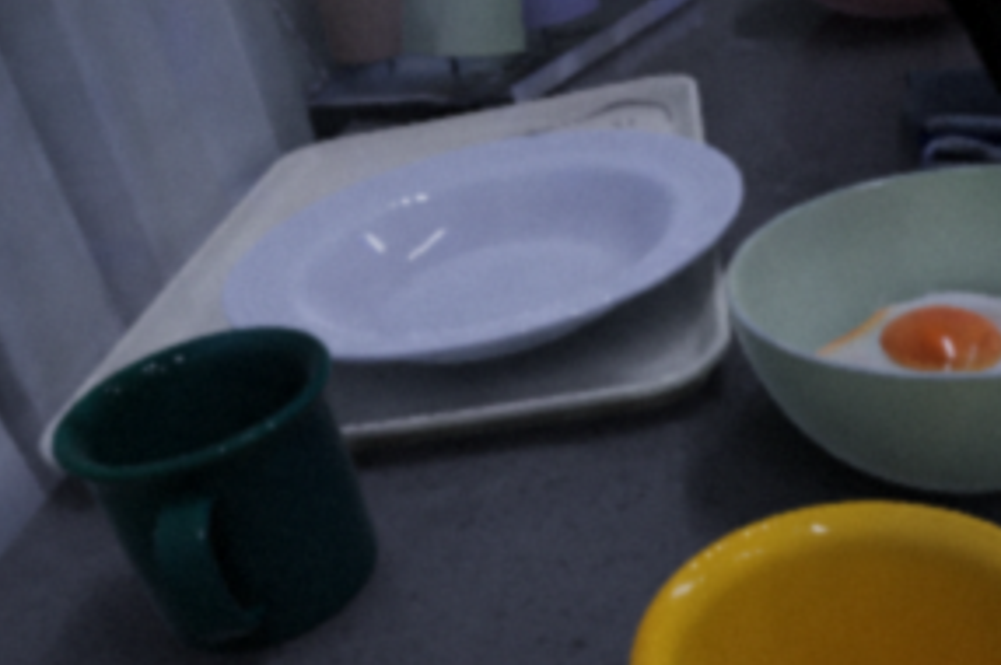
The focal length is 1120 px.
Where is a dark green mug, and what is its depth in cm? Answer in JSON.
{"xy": [267, 509], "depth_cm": 30.5}
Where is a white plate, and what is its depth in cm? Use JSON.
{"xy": [554, 267], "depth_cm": 49.8}
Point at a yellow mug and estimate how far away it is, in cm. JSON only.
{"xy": [796, 656], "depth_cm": 23.1}
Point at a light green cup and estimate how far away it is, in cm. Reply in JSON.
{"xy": [481, 15], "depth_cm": 73.4}
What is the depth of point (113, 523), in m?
0.309
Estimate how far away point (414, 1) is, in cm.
74.0
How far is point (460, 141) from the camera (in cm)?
71.1
